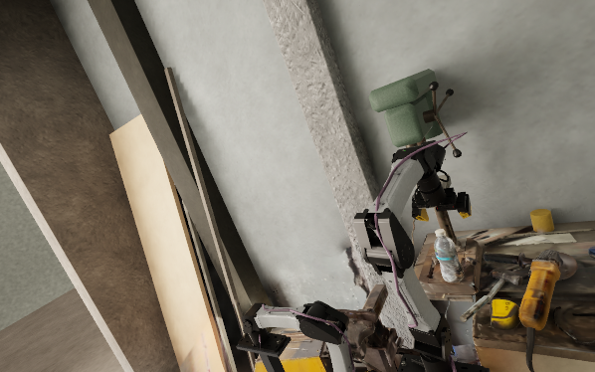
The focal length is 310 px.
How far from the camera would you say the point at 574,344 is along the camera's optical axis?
2.514ft

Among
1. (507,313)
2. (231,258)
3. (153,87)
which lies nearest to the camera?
(507,313)

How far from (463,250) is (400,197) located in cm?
67.3

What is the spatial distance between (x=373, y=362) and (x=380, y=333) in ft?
0.429

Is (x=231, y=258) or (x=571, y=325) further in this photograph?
(x=231, y=258)

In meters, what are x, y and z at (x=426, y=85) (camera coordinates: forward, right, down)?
(1.006, 0.428, -0.335)

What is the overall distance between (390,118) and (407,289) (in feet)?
1.796

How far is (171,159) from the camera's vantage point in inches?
80.73

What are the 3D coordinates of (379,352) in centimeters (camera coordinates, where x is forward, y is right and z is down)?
(121.1, 32.3, 65.5)

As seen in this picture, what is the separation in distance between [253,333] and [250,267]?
1162mm

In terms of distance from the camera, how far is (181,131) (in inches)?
78.47

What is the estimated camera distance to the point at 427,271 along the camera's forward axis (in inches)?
44.07

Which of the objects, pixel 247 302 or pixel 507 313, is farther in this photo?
pixel 247 302

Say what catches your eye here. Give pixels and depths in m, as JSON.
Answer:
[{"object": "angle grinder", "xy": [557, 270], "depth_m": 0.872}, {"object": "flat pale rectangular sheet", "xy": [549, 238], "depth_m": 1.085}, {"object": "black grinder cord", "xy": [530, 335], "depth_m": 0.805}]

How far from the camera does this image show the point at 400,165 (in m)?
0.708

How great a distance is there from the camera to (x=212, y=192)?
2.100 meters

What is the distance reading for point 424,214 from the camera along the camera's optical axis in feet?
2.946

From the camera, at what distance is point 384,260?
2.087 feet
